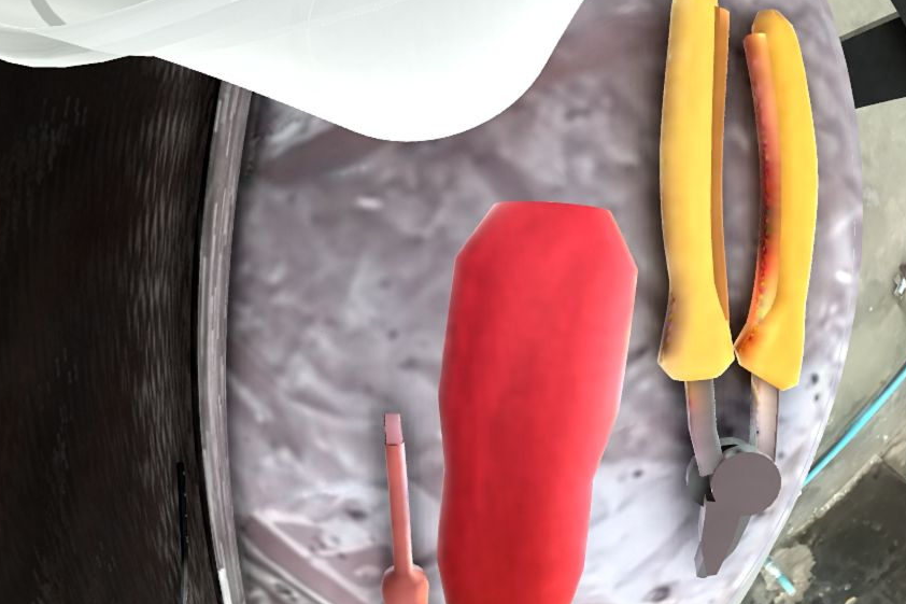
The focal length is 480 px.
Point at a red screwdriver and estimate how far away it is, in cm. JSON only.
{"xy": [494, 397], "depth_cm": 5.0}
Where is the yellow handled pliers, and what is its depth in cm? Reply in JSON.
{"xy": [701, 310], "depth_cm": 13.5}
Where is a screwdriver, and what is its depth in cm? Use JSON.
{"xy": [405, 599], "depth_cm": 16.3}
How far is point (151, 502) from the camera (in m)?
0.131
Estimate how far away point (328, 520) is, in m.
0.178
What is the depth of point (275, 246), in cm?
15.1
